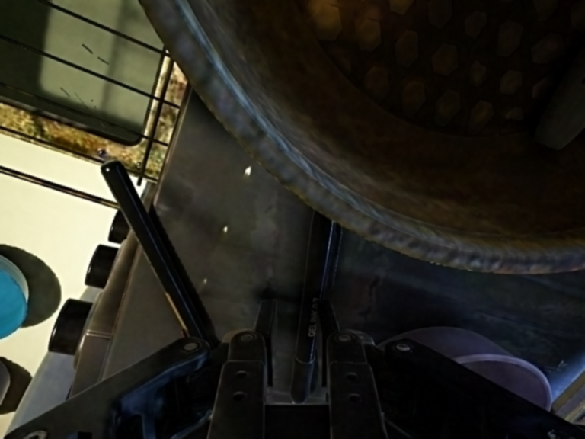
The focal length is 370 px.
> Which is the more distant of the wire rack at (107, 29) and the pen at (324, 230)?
Comparing the pen at (324, 230) and the wire rack at (107, 29), the more distant object is the wire rack.
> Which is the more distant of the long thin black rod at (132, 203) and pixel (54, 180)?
Comparing pixel (54, 180) and the long thin black rod at (132, 203), the more distant object is pixel (54, 180).
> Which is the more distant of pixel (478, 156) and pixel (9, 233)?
Comparing pixel (9, 233) and pixel (478, 156), the more distant object is pixel (9, 233).
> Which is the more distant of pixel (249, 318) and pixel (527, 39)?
Comparing pixel (527, 39) and pixel (249, 318), the more distant object is pixel (249, 318).
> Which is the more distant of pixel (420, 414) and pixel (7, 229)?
Comparing pixel (7, 229) and pixel (420, 414), the more distant object is pixel (7, 229).
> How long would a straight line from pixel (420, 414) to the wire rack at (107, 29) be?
The direct distance between pixel (420, 414) and the wire rack at (107, 29) works out to 246 mm.
